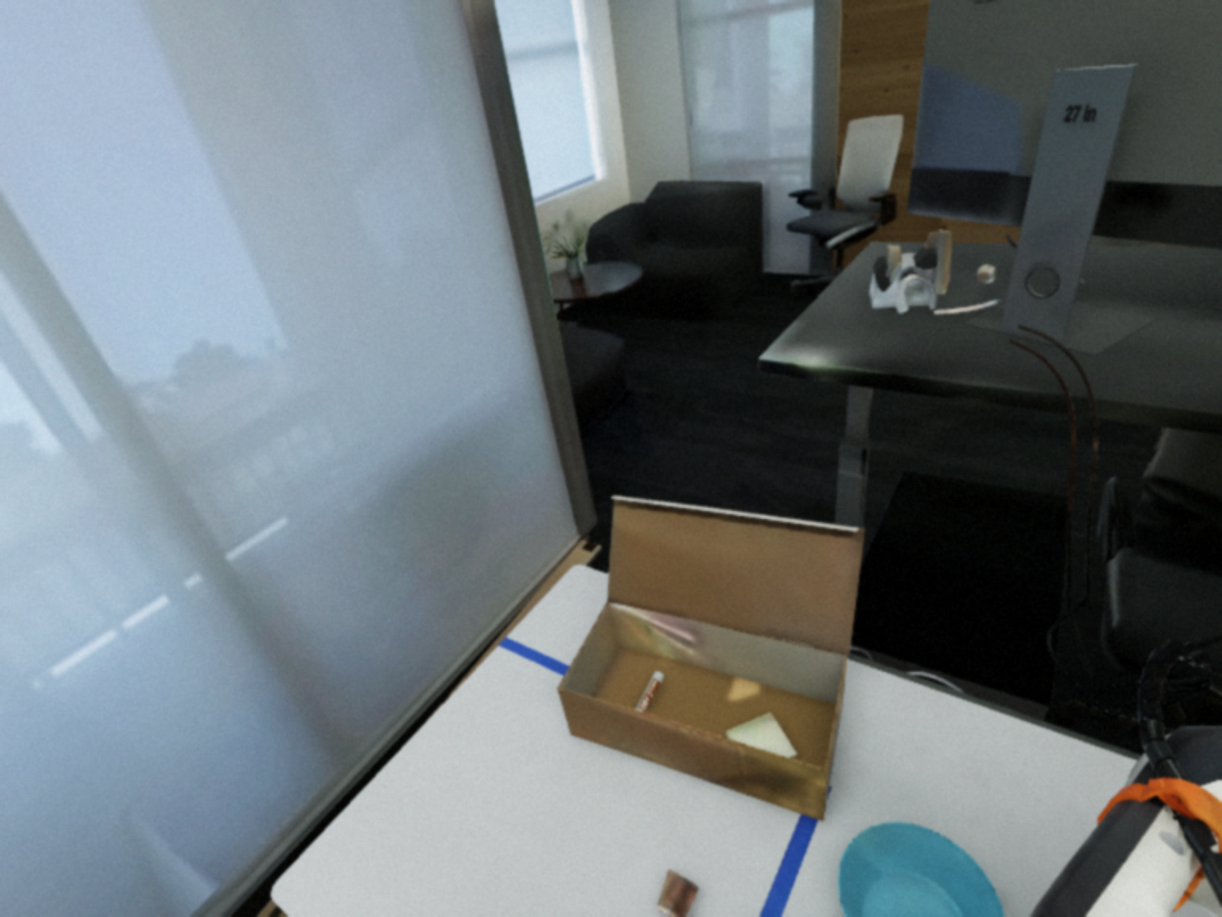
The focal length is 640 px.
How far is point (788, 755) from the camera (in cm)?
95.2
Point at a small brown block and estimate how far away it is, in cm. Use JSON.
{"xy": [670, 900], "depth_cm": 81.0}
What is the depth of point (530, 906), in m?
0.841
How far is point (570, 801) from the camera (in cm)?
95.4
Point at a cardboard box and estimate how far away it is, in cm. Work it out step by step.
Location: (700, 608)
Edge pixels: (687, 773), (731, 509)
Span in the image = sqrt((731 - 687)^2 + (773 - 509)^2) = 268 px
Real span ≈ 40.0 cm
Distance = focal length * real span / span in the image = 640 * 40.0 / 268 = 95.5 cm
